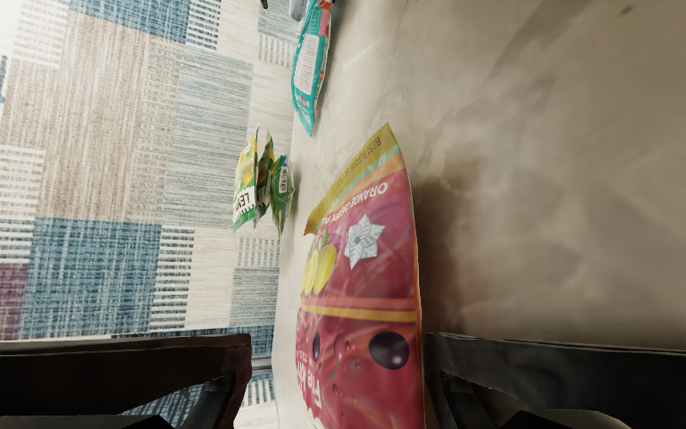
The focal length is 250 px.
the green snack bag at pixel (245,182) distance to camera (cm):
37.1
straight-line distance the green snack bag at pixel (245,182) to the point at (531,234) (cm):
36.8
estimated depth of the point at (681,291) (cm):
4.0
depth reading for the point at (453,28) (cm):
9.5
more distant: the point at (400,135) or the point at (531,234):
point at (400,135)
the point at (505,239) z distance from camera (cm):
6.8
